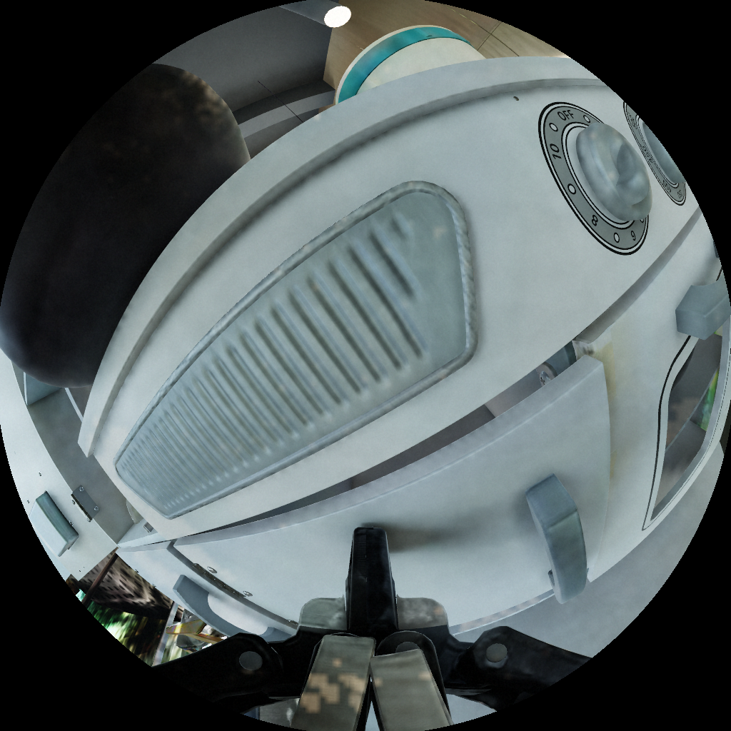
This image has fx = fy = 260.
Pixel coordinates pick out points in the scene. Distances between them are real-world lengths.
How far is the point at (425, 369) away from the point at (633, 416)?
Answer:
approximately 9.8 centimetres
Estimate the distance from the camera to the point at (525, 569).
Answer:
approximately 8.2 centimetres
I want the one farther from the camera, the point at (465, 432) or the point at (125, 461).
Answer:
the point at (465, 432)
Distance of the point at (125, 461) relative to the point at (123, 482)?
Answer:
approximately 3.2 centimetres
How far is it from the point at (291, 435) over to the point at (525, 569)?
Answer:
approximately 13.4 centimetres
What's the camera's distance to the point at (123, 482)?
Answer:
approximately 9.1 centimetres
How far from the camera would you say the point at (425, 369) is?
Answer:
approximately 6.1 centimetres
